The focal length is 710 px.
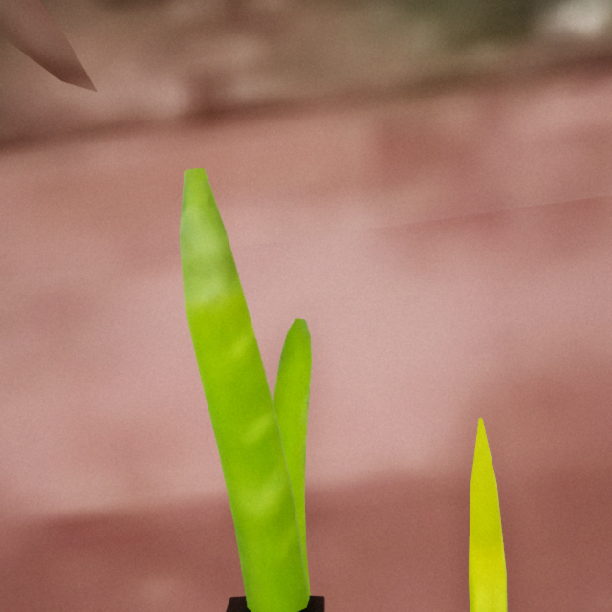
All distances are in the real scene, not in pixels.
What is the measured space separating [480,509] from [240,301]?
0.406 ft

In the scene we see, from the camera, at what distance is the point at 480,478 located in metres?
0.218

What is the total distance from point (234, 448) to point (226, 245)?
0.039 metres

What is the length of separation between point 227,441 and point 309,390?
0.086m

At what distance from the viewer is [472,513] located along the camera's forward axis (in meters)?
0.221

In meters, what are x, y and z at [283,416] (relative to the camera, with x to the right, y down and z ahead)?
(-0.007, 0.034, 0.217)

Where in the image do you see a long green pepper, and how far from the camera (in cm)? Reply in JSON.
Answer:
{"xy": [258, 536], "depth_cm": 13.7}

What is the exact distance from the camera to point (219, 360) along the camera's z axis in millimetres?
134

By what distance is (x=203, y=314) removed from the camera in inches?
5.28

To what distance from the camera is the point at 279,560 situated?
138mm

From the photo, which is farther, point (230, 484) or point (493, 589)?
point (493, 589)

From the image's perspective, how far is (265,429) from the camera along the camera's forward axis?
13.7 centimetres

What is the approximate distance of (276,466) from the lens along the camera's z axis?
5.43 inches

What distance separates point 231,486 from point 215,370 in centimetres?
2.3

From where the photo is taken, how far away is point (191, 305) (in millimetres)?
135

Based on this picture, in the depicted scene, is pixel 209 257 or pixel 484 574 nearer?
pixel 209 257

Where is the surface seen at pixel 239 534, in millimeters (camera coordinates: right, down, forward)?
(-13, 45, 140)
